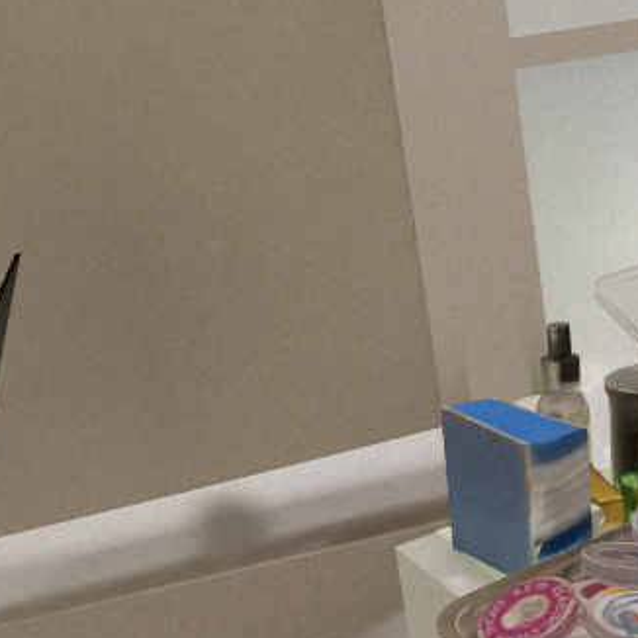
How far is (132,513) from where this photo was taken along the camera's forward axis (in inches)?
43.42

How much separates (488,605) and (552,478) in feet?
0.328

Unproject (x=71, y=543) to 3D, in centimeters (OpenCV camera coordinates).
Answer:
(-18.1, 16.4, 108.8)

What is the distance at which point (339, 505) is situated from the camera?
1.100 metres

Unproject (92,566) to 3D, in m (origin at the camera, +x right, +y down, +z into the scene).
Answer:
(-0.165, 0.180, 1.083)

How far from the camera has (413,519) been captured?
111.4cm

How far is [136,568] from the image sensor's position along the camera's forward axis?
3.565ft

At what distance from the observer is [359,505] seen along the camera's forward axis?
110.1 centimetres

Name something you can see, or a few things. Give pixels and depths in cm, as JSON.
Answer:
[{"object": "blue topped box", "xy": [527, 515], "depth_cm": 85.7}]

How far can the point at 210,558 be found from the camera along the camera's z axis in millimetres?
1094

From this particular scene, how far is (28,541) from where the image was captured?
43.06 inches

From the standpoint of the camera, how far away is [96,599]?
3.595ft
